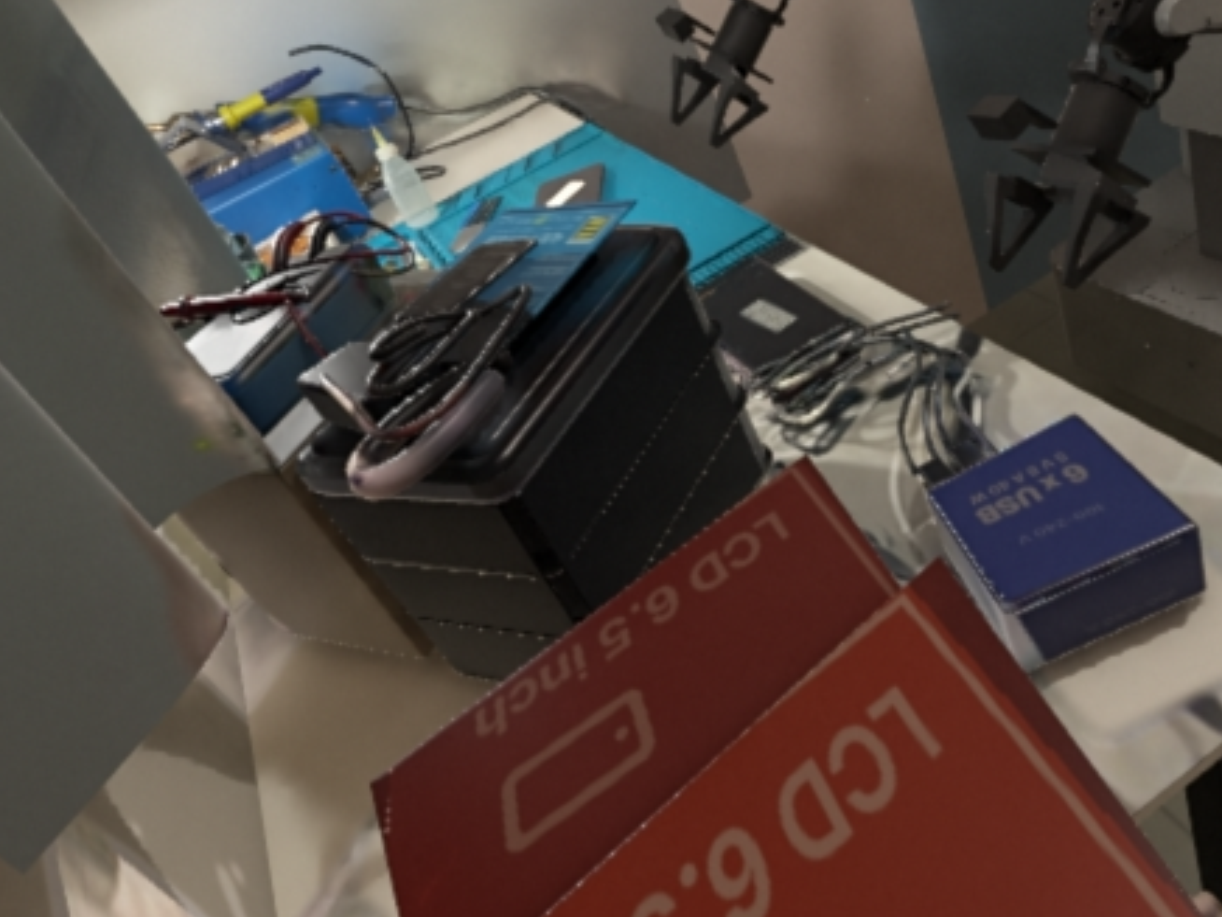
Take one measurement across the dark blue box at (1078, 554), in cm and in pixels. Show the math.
Physical size ~ 11.1 cm
Edge pixels: (1025, 435), (1114, 633)
Size in the image = sqrt((1114 - 1025)**2 + (633 - 435)**2) = 217 px
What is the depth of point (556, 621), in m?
0.548
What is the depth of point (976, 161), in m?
1.870
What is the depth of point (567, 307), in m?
0.565
